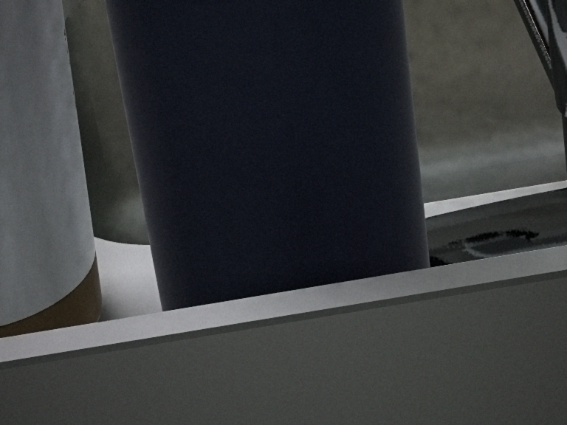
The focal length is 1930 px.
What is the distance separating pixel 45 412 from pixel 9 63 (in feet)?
0.492

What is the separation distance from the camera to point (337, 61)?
449 mm

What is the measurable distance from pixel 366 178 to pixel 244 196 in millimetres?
30

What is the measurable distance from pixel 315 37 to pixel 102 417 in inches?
3.91

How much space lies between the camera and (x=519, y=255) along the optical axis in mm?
444

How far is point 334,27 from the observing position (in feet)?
1.459

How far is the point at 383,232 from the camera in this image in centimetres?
47.8

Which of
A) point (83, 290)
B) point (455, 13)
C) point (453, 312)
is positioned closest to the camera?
point (453, 312)

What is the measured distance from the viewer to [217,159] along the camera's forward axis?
0.458m

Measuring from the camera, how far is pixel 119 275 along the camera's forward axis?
25.77 inches

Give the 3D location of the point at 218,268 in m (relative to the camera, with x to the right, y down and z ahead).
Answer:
(-0.016, 0.014, 0.475)

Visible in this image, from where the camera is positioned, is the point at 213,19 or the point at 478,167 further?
the point at 478,167

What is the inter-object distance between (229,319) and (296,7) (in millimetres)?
72

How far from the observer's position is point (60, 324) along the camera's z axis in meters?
0.601

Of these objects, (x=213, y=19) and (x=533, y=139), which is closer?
(x=213, y=19)

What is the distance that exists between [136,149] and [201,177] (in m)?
0.024

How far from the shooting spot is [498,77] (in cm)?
95.8

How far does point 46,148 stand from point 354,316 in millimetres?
174

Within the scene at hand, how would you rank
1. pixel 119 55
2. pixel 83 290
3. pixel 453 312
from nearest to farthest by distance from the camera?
1. pixel 453 312
2. pixel 119 55
3. pixel 83 290

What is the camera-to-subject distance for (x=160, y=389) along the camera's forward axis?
0.432 meters

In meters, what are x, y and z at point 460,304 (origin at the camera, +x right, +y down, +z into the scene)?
(0.039, 0.020, 0.429)

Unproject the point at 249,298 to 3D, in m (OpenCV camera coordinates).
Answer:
(-0.008, 0.020, 0.443)

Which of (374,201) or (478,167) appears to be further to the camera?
(478,167)
